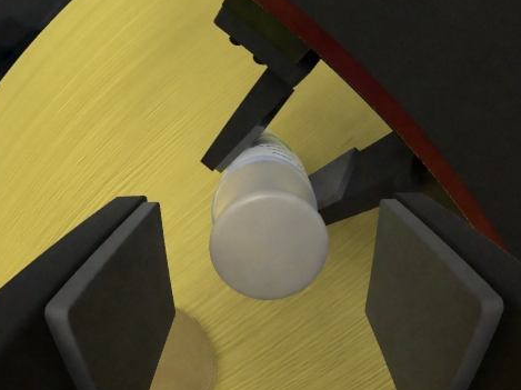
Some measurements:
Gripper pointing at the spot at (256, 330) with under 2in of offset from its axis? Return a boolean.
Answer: false
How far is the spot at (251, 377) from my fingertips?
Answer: The gap is 0.211m.
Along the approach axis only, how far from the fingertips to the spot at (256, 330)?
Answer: Roughly 0.140m ahead of the tips.
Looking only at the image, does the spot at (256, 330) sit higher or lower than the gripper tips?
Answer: The spot at (256, 330) is lower in the image.
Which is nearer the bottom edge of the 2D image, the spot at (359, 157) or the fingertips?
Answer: The fingertips are closer to the bottom edge than the spot at (359, 157).
